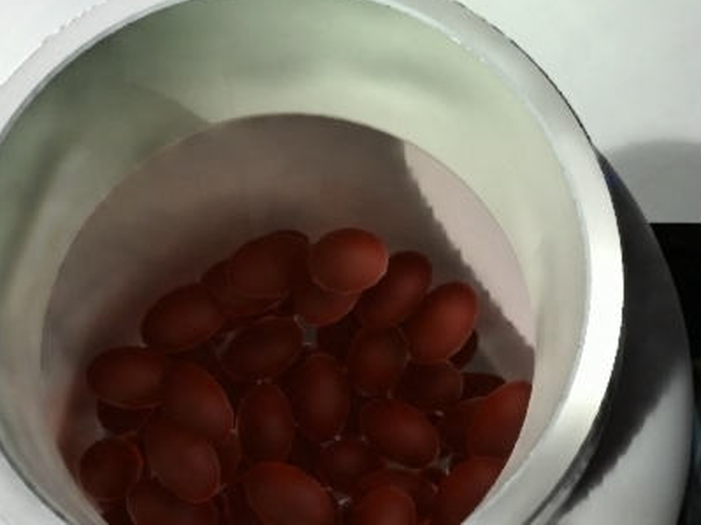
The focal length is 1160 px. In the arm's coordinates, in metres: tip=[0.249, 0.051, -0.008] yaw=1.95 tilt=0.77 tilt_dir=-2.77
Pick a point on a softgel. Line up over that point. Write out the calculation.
Softgel: at (332, 269)
Spot straight below the gripper: (304, 285)
Gap right in the picture ~ 0.003 m
Gap up in the picture ~ 0.001 m
Picture right, in the arm's axes = (cos(yaw), sin(yaw)) = (cos(1.95), sin(1.95)) = (-0.370, 0.929)
Picture up, in the arm's axes = (-sin(yaw), cos(yaw)) = (-0.929, -0.370)
Move = gap right * picture right + gap up * picture up = 0.003 * (-0.370, 0.929) + 0.001 * (-0.929, -0.370) = (-0.002, 0.002) m
Goal = tip + move = (0.249, 0.051) + (-0.002, 0.002) = (0.247, 0.053) m
Distance to move = sqrt((-0.002)**2 + 0.002**2) = 0.003 m
Lined up already (within 0.02 m)? 0.003 < 0.02, so yes
